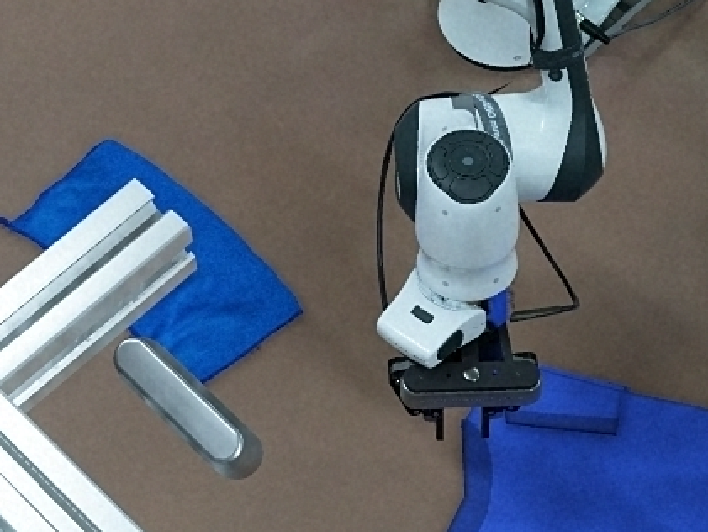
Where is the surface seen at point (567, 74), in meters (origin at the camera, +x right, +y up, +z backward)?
(0.181, 0.162, -2.000)

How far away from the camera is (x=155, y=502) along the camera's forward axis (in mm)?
2245

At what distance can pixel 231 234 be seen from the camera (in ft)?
7.866

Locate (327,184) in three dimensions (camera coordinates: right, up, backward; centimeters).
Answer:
(-2.8, 8.5, -243.3)

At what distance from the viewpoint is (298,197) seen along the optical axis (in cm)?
242.5

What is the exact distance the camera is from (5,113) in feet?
8.172

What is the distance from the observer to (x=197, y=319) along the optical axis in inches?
92.34

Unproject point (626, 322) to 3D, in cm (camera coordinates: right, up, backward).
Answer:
(26.9, -5.6, -233.9)

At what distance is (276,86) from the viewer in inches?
98.42

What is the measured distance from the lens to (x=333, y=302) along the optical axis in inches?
92.85

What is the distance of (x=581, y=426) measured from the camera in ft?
7.442

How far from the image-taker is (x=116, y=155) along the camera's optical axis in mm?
2452
